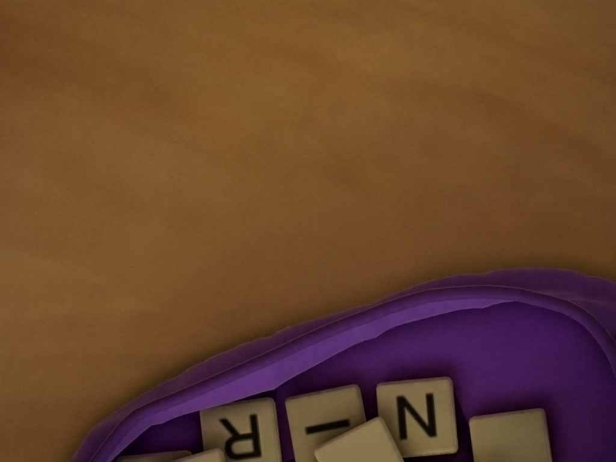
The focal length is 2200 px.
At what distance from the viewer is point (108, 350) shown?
1.900 ft

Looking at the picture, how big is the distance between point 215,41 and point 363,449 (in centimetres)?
12.8

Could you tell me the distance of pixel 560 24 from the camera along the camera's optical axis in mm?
587

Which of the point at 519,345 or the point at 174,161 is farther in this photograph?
the point at 174,161

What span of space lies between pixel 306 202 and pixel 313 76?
35 millimetres

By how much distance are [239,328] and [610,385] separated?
0.329 ft

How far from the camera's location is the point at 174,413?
0.531 metres

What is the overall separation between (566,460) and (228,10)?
0.157 metres

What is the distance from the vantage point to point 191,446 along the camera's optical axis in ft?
1.795

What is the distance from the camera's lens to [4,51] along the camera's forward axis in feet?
1.980

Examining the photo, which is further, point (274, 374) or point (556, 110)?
point (556, 110)

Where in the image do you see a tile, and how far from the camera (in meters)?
(399, 403), 0.539 meters

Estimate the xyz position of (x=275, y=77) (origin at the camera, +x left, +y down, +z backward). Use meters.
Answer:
(0.009, -0.041, -0.593)

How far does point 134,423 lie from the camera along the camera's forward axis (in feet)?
1.728

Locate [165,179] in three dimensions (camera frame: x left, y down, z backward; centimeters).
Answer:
(3.8, -1.4, -58.9)

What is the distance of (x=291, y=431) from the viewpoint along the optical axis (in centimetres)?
54.1

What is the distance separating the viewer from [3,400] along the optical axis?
0.579 metres
